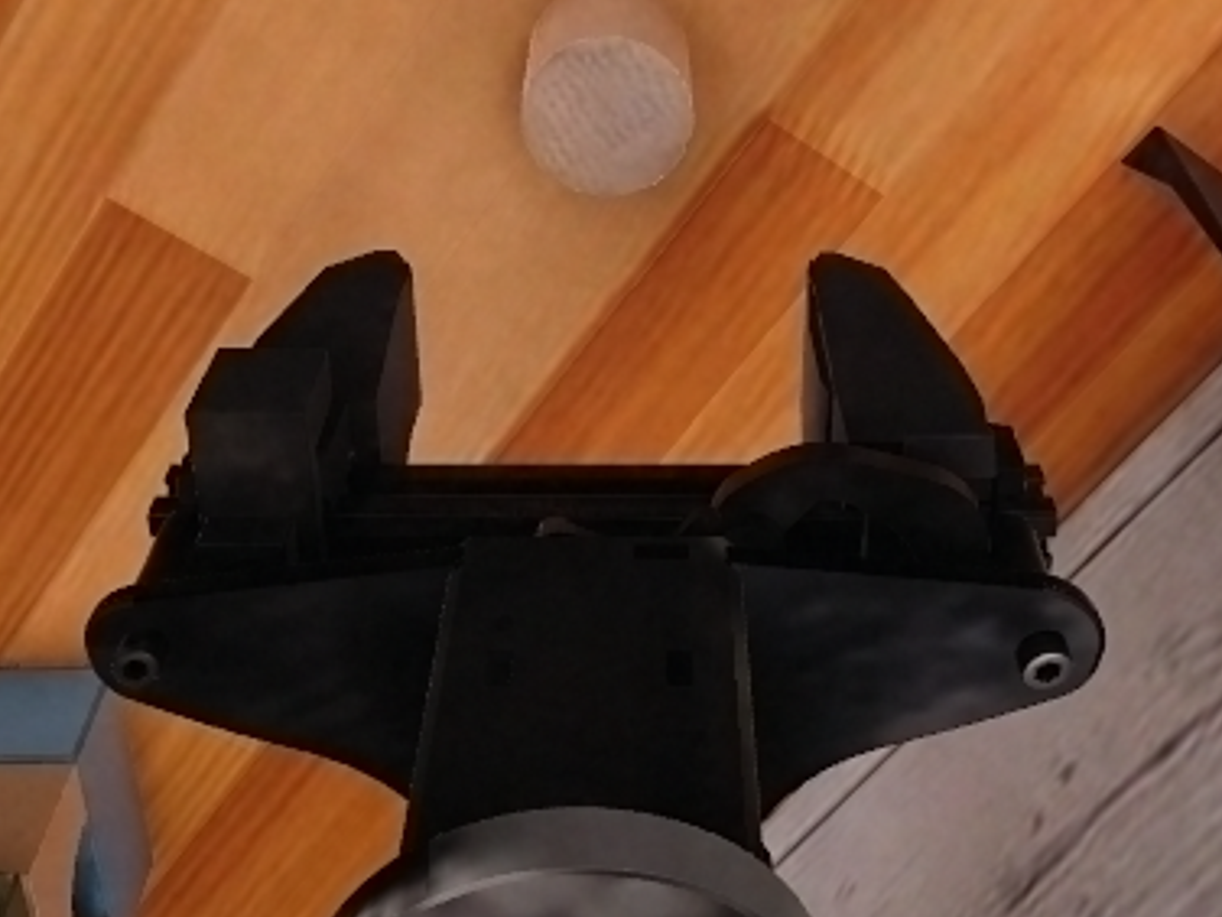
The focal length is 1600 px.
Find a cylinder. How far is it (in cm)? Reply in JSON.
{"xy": [596, 112], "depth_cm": 26.3}
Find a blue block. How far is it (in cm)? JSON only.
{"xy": [21, 697], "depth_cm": 34.5}
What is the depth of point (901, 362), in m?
0.186
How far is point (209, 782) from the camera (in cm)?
37.2
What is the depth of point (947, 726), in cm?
16.6
